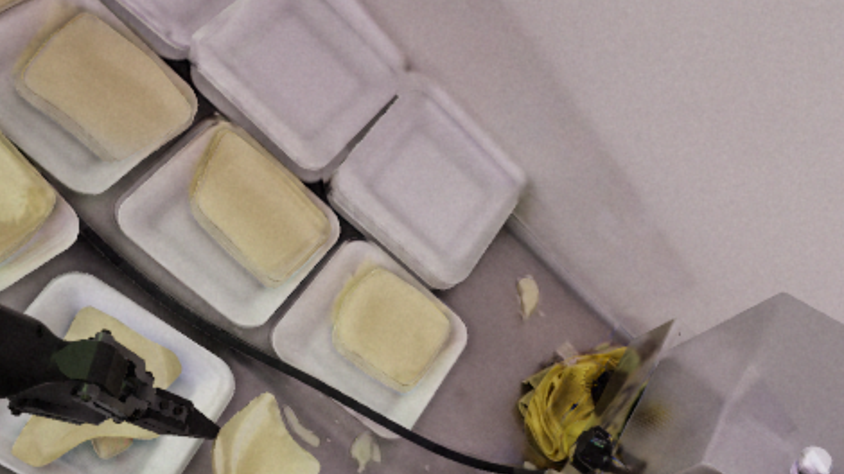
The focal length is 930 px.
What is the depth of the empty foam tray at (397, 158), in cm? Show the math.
Actual span ≈ 15.0 cm
Edges: (371, 130), (493, 238)
Span in the image = sqrt((493 - 371)^2 + (238 - 130)^2) = 163 px
Distance from the camera = focal length * actual span / span in the image = 930 * 15.0 / 163 = 85.6 cm
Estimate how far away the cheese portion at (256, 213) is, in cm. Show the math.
Actual span ≈ 11.5 cm
Edges: (204, 161), (305, 262)
Span in the image = sqrt((305 - 204)^2 + (262 - 161)^2) = 143 px
Distance from the camera = focal length * actual span / span in the image = 930 * 11.5 / 143 = 74.8 cm
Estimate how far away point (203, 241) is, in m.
0.772
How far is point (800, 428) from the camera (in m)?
0.697
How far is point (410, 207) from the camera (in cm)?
86.9
